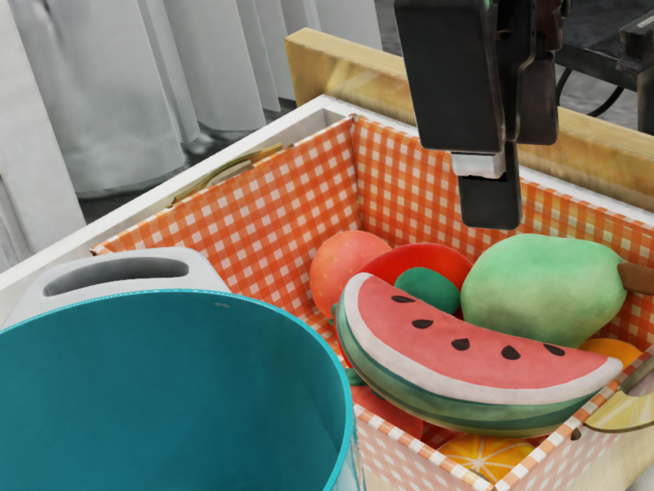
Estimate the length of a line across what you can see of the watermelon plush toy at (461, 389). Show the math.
True size ≈ 4.8 cm
Endpoints: (448, 429), (483, 328)
Size in pixels = √((483 - 448)² + (429 - 328)²) = 107 px
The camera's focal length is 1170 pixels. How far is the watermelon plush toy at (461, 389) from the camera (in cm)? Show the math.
Distance = focal length × true size / size in pixels = 1170 × 4.8 / 107 = 52.5 cm
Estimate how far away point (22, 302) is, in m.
0.300
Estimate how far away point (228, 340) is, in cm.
29.8
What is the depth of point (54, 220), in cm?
73.3
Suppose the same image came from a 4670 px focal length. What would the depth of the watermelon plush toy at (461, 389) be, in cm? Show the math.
Distance = focal length × true size / size in pixels = 4670 × 4.8 / 107 = 209.5 cm
